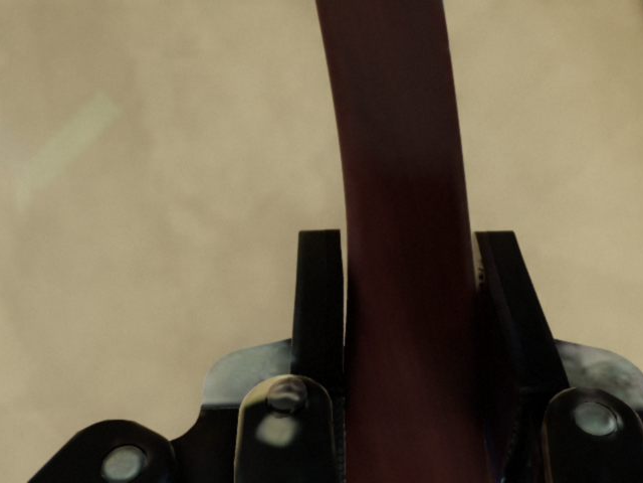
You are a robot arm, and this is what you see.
**Who is nearer to the camera, point (x=406, y=81) or point (x=627, y=308)?**
point (x=406, y=81)

**Of the two, point (x=565, y=299) and point (x=254, y=360), which is closest to the camera?**
point (x=254, y=360)

**I need to know: is point (x=114, y=76) nearer the camera than point (x=408, y=277) is?**
no

**Does the gap between the lens and point (x=233, y=105) exceed 30 centimetres?**
no

**How far from point (x=114, y=76) is point (x=408, y=277)? Answer in cm.**
10.7

**How far is point (x=233, y=105) away from point (x=406, y=81)? Answer in cm.**
8.7

